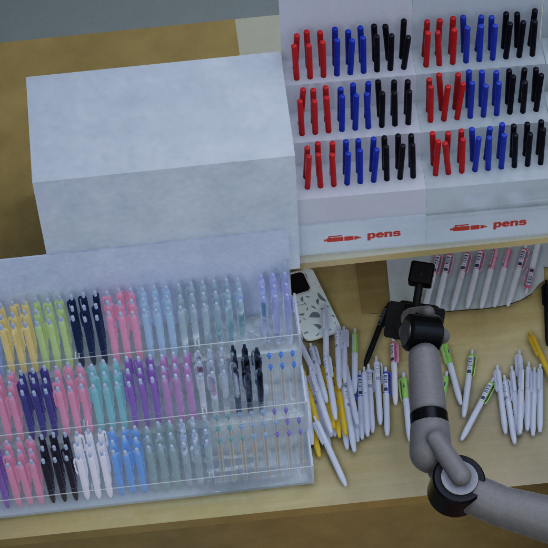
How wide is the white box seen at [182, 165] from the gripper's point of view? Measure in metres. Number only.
0.29
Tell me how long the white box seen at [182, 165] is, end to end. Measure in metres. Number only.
0.42
